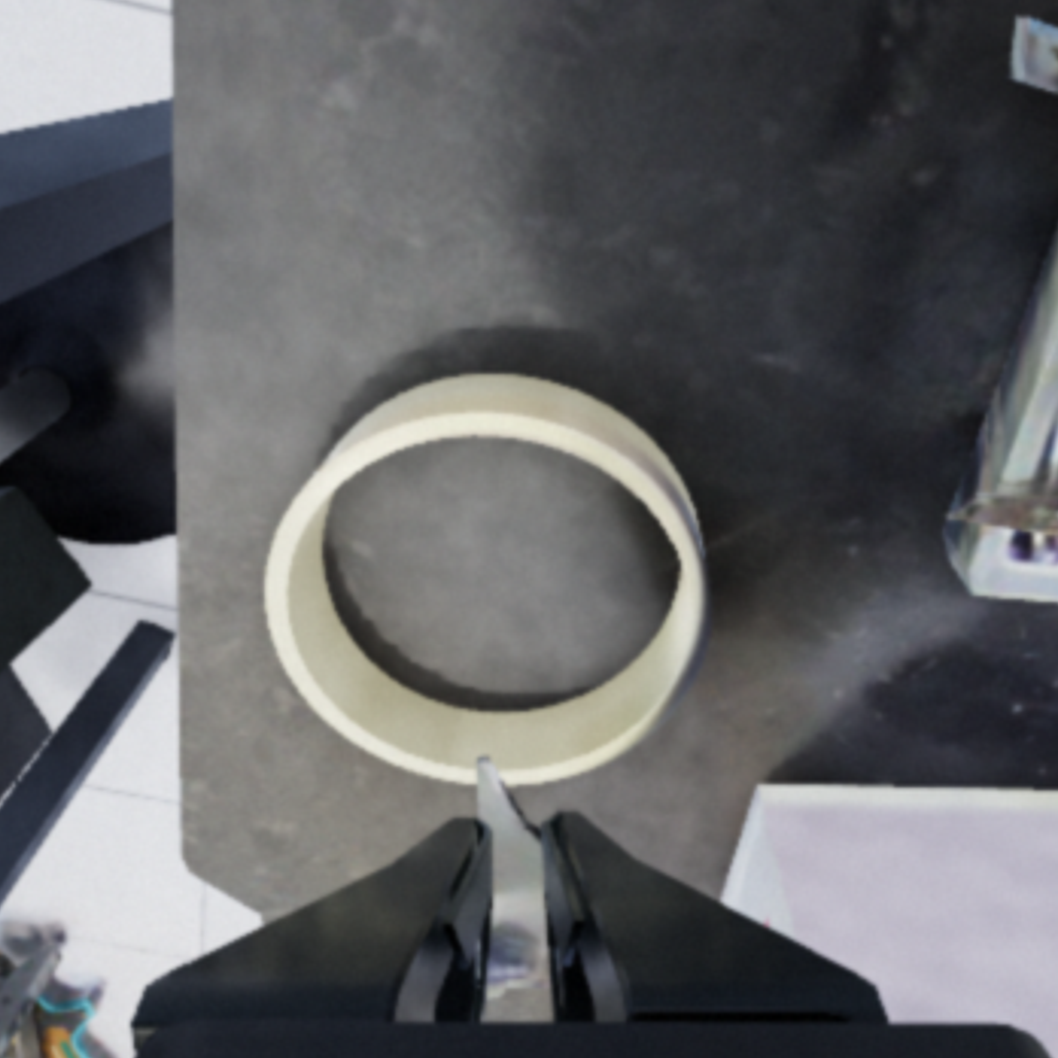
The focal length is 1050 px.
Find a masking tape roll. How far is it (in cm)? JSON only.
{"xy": [424, 737], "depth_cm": 25.8}
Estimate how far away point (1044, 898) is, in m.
0.240
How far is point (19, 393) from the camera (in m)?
0.960
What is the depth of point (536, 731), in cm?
26.4
